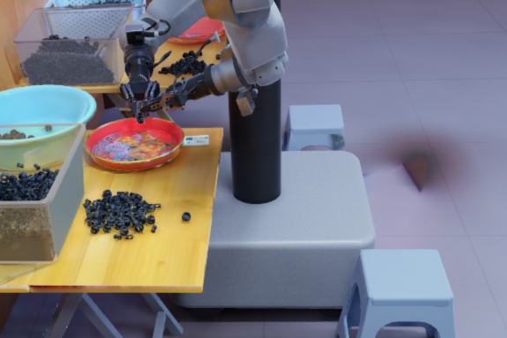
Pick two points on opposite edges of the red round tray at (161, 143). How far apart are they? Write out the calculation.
Real size ≈ 21.7 cm
Edges: (84, 143), (181, 143)
Size in pixels = 181 − 84 = 97 px
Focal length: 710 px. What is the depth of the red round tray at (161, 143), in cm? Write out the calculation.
Depth = focal length × real size ÷ size in pixels = 710 × 21.7 ÷ 97 = 158.8 cm
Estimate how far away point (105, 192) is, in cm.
139.6
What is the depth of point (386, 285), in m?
1.46
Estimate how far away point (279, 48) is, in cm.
130.6
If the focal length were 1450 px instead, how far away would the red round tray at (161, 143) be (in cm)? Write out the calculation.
Depth = focal length × real size ÷ size in pixels = 1450 × 21.7 ÷ 97 = 324.4 cm
